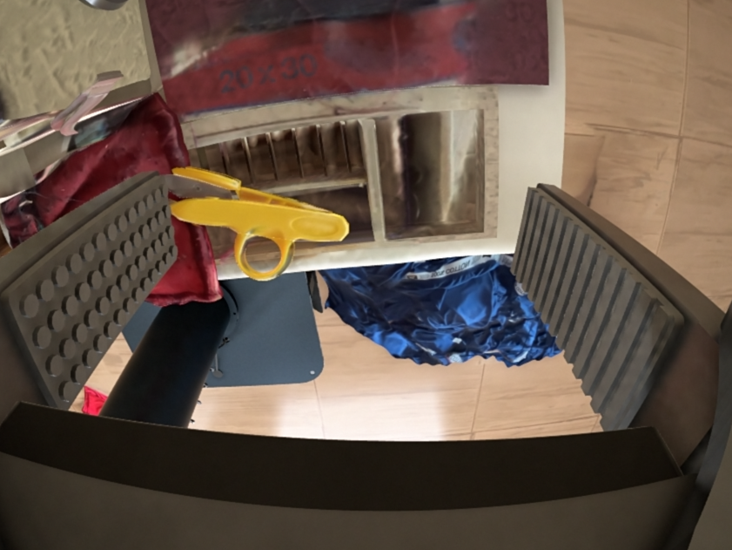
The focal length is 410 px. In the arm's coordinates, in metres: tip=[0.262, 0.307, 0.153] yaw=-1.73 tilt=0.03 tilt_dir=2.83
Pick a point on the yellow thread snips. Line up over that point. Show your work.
Yellow thread snips: pixel (287, 218)
Going straight down, the gripper lands at: (353, 120)
Gap right in the image ≈ -0.035 m
Gap up in the image ≈ -0.052 m
Image right, in the arm's axes = (cos(yaw), sin(yaw)) = (cos(-1.73), sin(-1.73)) = (-0.159, -0.987)
Image up, in the arm's axes = (-sin(yaw), cos(yaw)) = (0.987, -0.159)
Move = gap right × image right + gap up × image up = -0.035 × (-0.159, -0.987) + (-0.052) × (0.987, -0.159) = (-0.046, 0.043) m
Goal = tip + move = (0.262, 0.307) + (-0.046, 0.043) = (0.216, 0.350) m
Length of the move = √((-0.046)² + 0.043²) = 0.063 m
Already lined up (within 0.02 m)? 0.063 ≥ 0.02, so no
